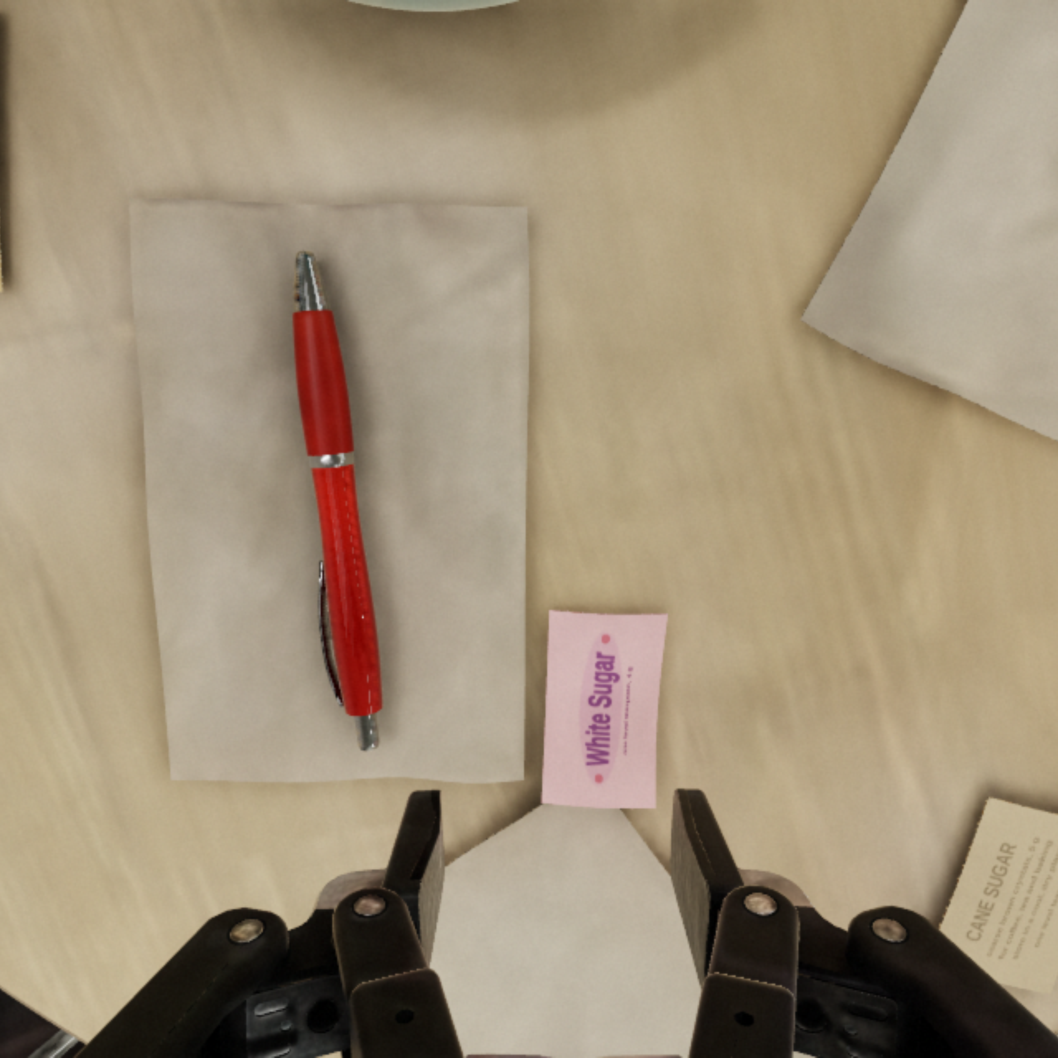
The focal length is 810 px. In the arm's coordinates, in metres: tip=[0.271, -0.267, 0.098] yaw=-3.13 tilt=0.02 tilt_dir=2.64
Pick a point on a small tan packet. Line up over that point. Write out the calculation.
Small tan packet: at (1005, 883)
Where the gripper would land: (545, 701)
Error right in the image ≈ 0.144 m
Error up in the image ≈ -0.060 m
Image right, in the arm's axes = (cos(yaw), sin(yaw)) = (cos(-3.13), sin(-3.13)) = (-1.000, -0.012)
Image up, in the arm's axes = (-sin(yaw), cos(yaw)) = (0.012, -1.000)
Move = error right * image right + error up * image up = 0.144 * (-1.000, -0.012) + (-0.060) * (0.012, -1.000) = (-0.145, 0.058) m
Target = tip + move = (0.271, -0.267) + (-0.145, 0.058) = (0.126, -0.209) m
Distance to move = sqrt((-0.145)^2 + 0.058^2) = 0.156 m
Lined up before the move (within 0.02 m)? 0.156 >= 0.02, so no
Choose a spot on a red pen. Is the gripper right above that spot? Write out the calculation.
Red pen: at (349, 686)
Where the gripper would land: (545, 701)
Error right in the image ≈ -0.055 m
Error up in the image ≈ 0.012 m
Image right, in the arm's axes = (cos(yaw), sin(yaw)) = (cos(-3.13), sin(-3.13)) = (-1.000, -0.012)
Image up, in the arm's axes = (-sin(yaw), cos(yaw)) = (0.012, -1.000)
Move = error right * image right + error up * image up = -0.055 * (-1.000, -0.012) + 0.012 * (0.012, -1.000) = (0.055, -0.011) m
Target = tip + move = (0.271, -0.267) + (0.055, -0.011) = (0.326, -0.278) m
Distance to move = sqrt(0.055^2 + (-0.011)^2) = 0.056 m
Lined up (within 0.02 m)? 0.056 >= 0.02, so no
